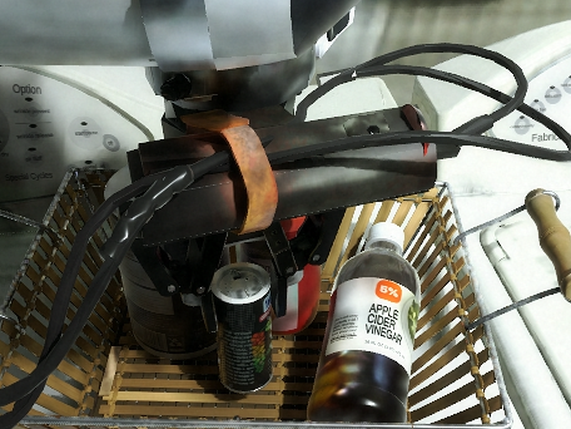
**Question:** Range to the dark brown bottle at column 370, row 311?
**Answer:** 49.6 centimetres

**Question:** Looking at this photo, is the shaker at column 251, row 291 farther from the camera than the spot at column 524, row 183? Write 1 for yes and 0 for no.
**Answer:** 0

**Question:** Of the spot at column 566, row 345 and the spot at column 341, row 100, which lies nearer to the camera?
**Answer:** the spot at column 566, row 345

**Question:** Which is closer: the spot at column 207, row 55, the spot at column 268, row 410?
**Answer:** the spot at column 207, row 55

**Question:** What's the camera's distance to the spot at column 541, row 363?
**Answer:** 56.0 centimetres

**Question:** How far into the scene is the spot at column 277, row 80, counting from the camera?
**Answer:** 32.6 centimetres

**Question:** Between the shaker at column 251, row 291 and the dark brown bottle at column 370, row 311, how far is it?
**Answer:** 9.5 centimetres

